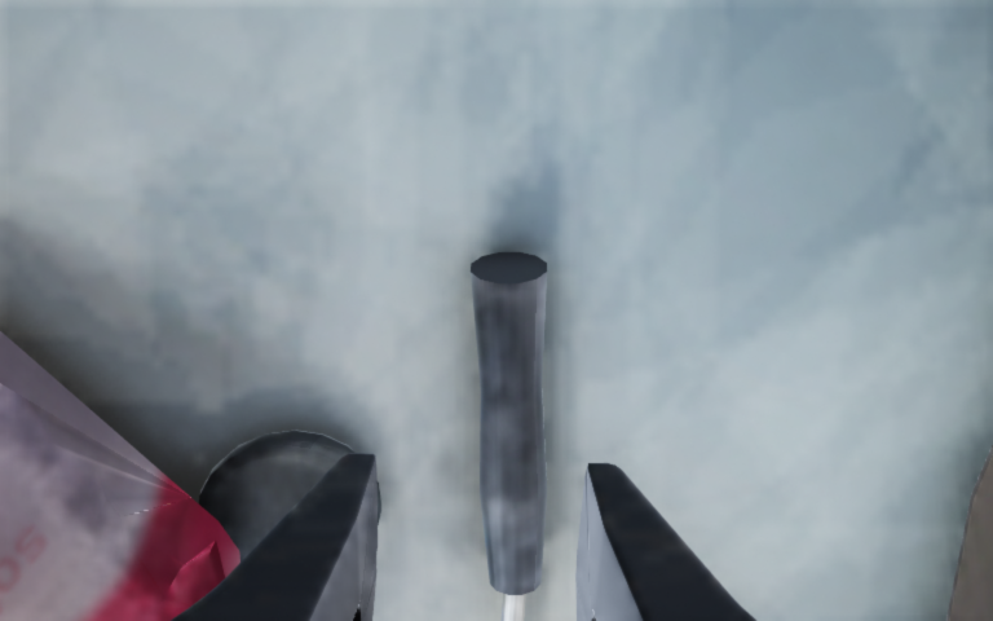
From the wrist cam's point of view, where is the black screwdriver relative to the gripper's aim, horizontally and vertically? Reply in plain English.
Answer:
Shift 0.003m right and 0.013m up.
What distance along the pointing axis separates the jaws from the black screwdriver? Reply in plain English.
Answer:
Estimated 0.011m.
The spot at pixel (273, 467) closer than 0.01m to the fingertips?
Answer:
No.
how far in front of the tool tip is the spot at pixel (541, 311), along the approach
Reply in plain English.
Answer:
0.012m forward.
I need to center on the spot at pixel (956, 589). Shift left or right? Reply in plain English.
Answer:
That's right.
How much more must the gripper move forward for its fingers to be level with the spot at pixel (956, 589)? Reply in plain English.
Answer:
Approx. 0.009m.
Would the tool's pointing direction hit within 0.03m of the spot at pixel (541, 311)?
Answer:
Yes.
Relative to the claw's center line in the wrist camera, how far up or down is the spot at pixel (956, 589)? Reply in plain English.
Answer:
Moving 0.019m down aligns it.
